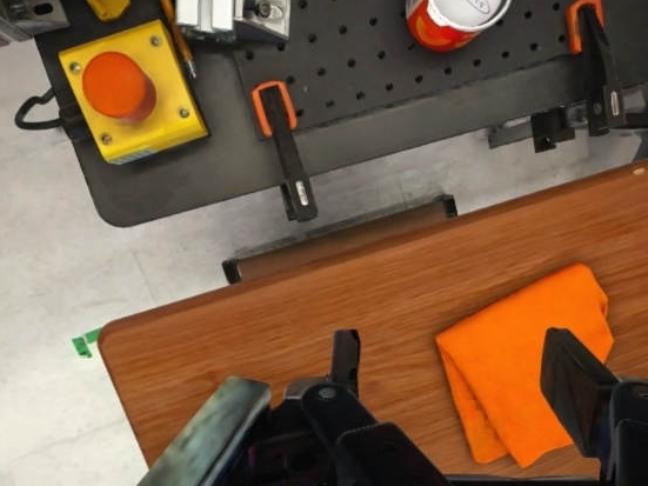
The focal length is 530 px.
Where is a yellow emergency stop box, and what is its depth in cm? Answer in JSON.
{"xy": [145, 67], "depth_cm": 35.9}
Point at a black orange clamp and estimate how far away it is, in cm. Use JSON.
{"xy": [598, 71], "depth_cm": 43.1}
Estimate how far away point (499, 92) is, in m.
0.454
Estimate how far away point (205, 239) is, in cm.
116.8
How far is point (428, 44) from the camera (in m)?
0.418
